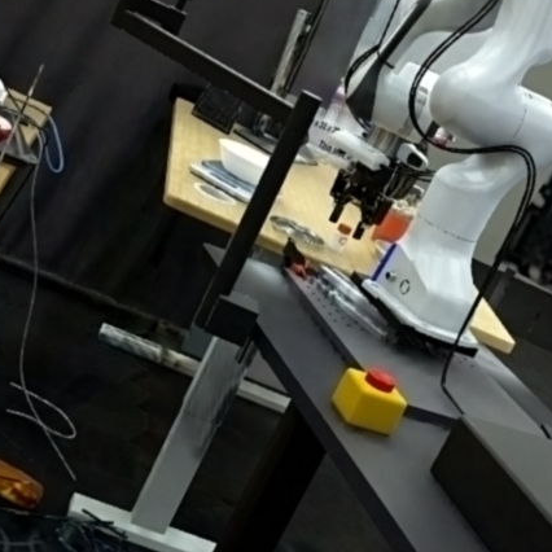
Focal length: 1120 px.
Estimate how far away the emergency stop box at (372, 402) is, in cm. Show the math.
Physical size ~ 9.1 cm
Edges: (339, 384), (400, 417)
Size in pixels = sqrt((400 - 339)**2 + (417 - 384)**2) = 69 px
Distance = focal length * physical size / size in pixels = 1120 * 9.1 / 69 = 147.7 cm
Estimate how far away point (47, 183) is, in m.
3.368
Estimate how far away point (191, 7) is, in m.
3.195
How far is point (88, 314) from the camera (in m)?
3.422
